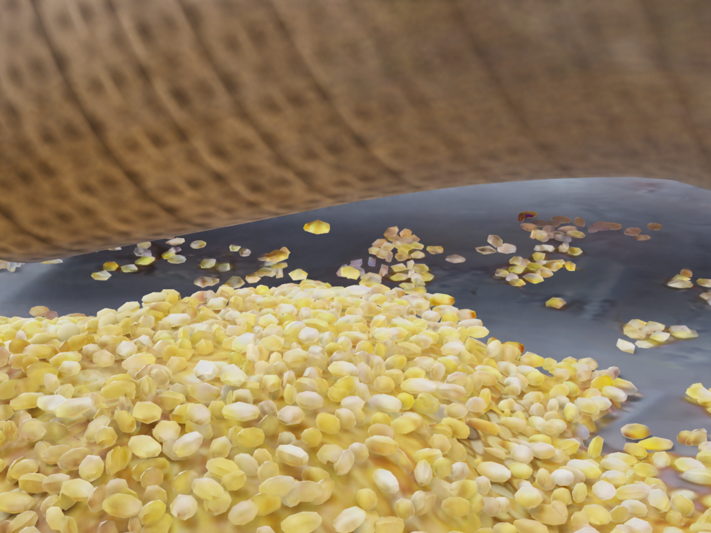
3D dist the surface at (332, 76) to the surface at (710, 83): 17.1cm
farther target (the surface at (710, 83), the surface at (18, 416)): the surface at (710, 83)
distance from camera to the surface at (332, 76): 46.0cm
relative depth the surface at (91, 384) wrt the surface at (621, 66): -10.2cm
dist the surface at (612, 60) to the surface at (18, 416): 29.4cm
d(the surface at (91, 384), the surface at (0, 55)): 21.1cm
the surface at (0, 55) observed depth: 47.4cm
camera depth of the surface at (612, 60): 44.3cm
